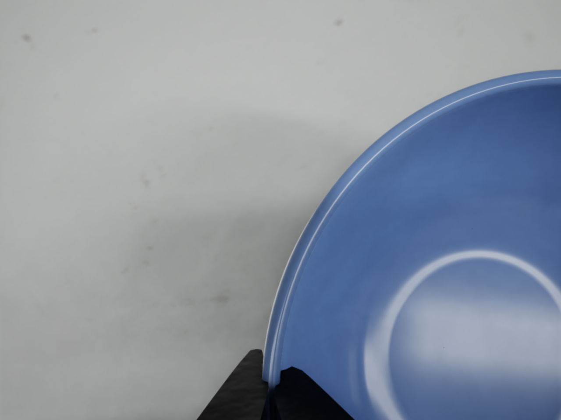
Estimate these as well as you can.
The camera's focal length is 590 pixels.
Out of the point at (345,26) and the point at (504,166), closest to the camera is the point at (504,166).
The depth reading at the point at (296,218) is 21.1cm.
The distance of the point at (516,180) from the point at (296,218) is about 7.7cm.
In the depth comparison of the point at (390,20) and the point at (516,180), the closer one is the point at (516,180).
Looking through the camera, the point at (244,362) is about 12.0cm away.
